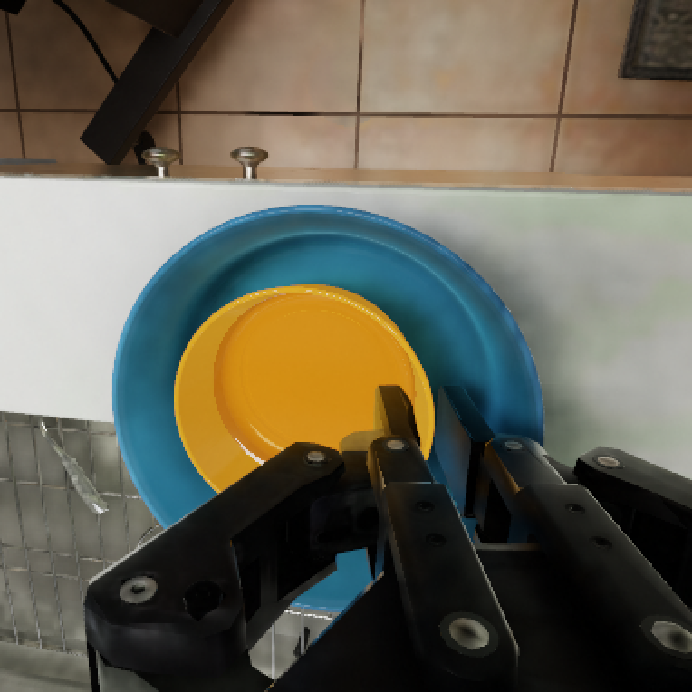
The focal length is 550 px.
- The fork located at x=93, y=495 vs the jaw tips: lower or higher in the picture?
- lower
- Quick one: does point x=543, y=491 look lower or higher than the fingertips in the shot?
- lower
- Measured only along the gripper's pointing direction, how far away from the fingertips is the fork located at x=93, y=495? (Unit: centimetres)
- around 27 centimetres
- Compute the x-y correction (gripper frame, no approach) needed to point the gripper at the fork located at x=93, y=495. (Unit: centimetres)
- 23 centimetres to the left, 20 centimetres down
